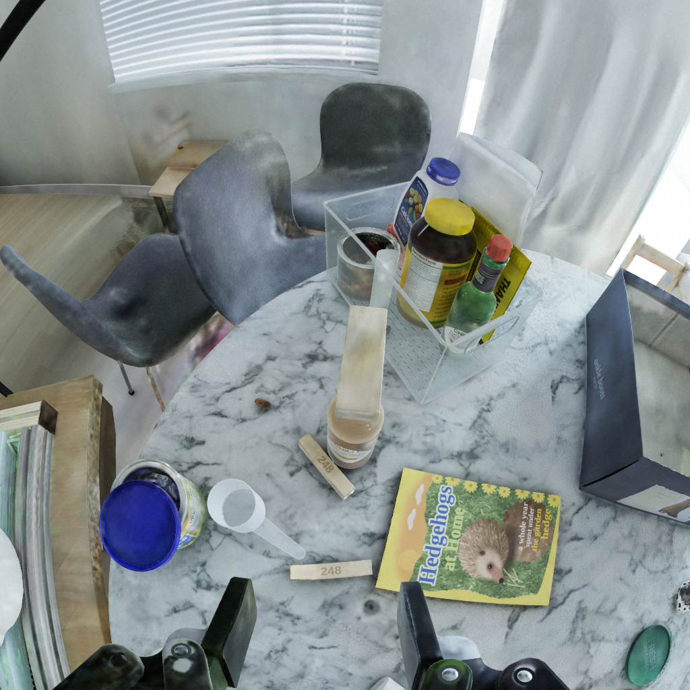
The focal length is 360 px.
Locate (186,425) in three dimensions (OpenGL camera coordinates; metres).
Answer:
(-0.185, -0.094, -0.381)

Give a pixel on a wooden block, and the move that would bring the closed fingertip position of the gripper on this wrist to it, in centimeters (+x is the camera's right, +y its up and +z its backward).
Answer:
(360, 323), offset (1.8, 10.5, -12.2)

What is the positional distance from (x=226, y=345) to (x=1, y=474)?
0.391m

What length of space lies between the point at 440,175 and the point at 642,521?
20.08 inches

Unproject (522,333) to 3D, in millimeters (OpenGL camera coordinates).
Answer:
(258, 17, -476)

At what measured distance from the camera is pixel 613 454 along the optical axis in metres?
0.298

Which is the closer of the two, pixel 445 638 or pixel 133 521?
pixel 445 638

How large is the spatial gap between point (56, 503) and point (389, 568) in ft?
1.381

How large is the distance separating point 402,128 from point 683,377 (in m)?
1.173

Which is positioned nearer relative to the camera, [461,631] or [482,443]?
[461,631]

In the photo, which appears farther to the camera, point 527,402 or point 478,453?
point 527,402

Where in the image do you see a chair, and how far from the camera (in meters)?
(155, 323), 0.847 meters

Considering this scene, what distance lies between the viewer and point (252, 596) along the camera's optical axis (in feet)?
0.333

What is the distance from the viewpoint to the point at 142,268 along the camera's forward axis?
94.9cm

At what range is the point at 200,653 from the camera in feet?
0.205

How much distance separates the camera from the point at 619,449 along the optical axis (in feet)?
0.952

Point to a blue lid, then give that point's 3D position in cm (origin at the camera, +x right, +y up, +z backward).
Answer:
(135,527), at (-19.0, -16.5, -25.5)

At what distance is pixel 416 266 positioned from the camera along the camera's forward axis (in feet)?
1.297

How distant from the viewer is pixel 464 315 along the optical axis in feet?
1.230

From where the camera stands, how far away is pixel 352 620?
0.888 feet
